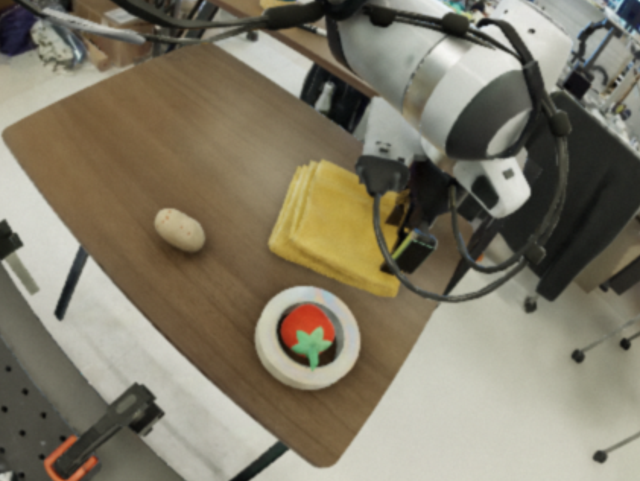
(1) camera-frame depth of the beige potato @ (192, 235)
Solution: 43.2 cm
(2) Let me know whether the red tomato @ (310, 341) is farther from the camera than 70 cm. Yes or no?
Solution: no
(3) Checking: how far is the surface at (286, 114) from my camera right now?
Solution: 64.7 cm
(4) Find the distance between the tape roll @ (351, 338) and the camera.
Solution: 43.3 cm
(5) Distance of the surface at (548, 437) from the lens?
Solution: 125.7 cm
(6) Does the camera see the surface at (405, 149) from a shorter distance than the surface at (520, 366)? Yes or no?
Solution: yes
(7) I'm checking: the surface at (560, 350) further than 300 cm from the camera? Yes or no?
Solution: no
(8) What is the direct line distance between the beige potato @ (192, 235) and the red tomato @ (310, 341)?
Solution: 17.5 cm
